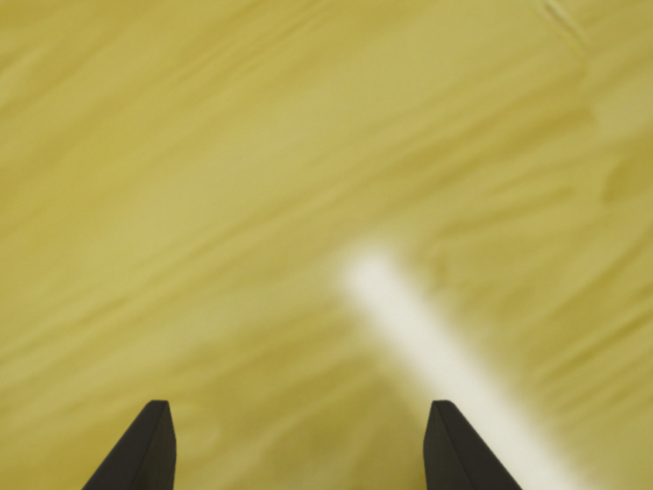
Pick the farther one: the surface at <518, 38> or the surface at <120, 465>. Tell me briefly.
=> the surface at <518, 38>
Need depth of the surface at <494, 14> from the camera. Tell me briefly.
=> Looks like 22.7 centimetres.
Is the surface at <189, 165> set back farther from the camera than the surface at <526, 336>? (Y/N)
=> Y
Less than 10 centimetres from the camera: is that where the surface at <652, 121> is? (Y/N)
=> N
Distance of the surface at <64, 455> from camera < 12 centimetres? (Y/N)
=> N
